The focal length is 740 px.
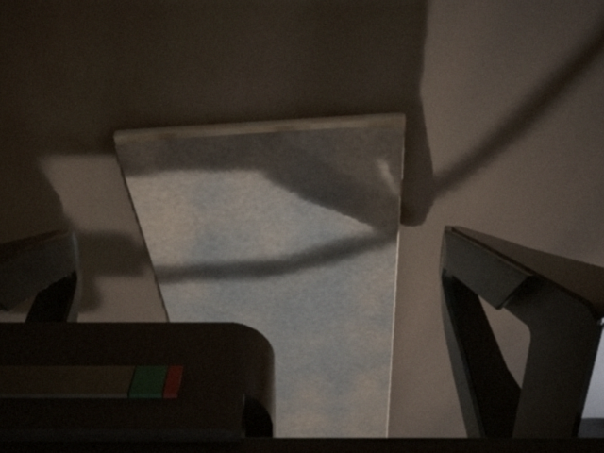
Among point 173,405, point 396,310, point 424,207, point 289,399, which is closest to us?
point 173,405

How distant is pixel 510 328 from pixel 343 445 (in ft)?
0.510

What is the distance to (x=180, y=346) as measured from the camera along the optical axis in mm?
91

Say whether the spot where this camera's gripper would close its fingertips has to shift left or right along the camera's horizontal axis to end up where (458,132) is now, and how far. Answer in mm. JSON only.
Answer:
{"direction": "right", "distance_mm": 44}

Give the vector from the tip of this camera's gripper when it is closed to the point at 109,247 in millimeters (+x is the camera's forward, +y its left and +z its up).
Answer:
(14, 40, 2)

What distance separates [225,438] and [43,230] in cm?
12.3

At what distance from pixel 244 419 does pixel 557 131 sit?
0.111 m

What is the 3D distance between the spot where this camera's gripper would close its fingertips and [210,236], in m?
0.015

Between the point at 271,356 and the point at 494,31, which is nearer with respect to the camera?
the point at 271,356

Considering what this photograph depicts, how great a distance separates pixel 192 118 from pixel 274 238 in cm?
3.9

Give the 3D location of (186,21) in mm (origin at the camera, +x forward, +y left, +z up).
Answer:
(143, 22, 40)

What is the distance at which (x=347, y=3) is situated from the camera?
14.2cm

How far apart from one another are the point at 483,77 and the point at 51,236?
3.86 inches

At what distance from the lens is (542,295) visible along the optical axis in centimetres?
11.6

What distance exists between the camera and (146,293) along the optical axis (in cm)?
20.6

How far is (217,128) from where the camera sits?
16.0 cm

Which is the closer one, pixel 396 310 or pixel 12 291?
pixel 12 291

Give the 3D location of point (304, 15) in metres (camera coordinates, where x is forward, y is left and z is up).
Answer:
(0.143, 0.000, 0.041)

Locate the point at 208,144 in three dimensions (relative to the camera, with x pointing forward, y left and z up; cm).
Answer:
(16.1, 2.0, 1.8)

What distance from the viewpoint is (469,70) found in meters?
0.154

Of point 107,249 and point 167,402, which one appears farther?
point 107,249

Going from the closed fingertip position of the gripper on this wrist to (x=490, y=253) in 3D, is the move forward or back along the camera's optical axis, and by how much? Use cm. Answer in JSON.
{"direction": "back", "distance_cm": 4.2}

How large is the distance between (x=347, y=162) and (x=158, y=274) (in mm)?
60

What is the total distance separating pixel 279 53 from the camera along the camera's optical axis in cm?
14.9

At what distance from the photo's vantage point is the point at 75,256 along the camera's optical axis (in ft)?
0.545

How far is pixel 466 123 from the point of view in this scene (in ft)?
0.538

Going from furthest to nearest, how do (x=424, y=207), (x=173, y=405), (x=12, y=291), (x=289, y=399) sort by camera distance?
(x=289, y=399), (x=424, y=207), (x=12, y=291), (x=173, y=405)
